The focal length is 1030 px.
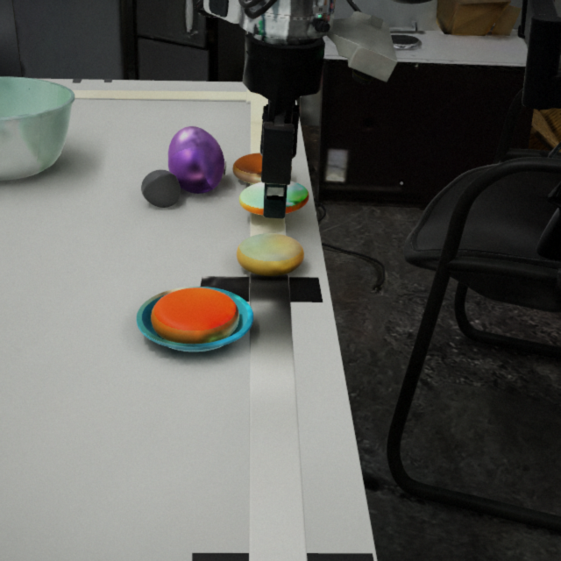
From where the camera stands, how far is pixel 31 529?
624 mm

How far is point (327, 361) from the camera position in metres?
0.805

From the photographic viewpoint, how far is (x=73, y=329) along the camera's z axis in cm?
83.9

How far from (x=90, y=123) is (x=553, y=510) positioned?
43.89 inches

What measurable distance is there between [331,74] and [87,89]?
1.541 m

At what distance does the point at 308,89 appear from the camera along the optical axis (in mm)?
959

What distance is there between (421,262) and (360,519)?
3.795 feet

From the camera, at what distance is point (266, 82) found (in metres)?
0.950

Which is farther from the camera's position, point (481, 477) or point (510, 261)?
point (481, 477)

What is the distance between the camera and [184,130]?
1.090m

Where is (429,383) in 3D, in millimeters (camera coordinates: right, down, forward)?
(322, 223, 2227)

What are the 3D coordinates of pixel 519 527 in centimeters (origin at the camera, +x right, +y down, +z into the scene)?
(42.3, 43.7, 182.1)

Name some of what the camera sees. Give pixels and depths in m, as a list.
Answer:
- black chair (491, 223): 1.866 m
- grey toy (152, 190): 1.052 m
- purple toy (194, 172): 1.070 m

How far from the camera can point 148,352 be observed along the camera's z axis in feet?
2.655

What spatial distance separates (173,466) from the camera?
682 millimetres

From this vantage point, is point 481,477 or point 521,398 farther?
point 521,398

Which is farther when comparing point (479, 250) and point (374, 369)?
point (374, 369)

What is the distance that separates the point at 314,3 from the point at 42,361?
39.3 centimetres
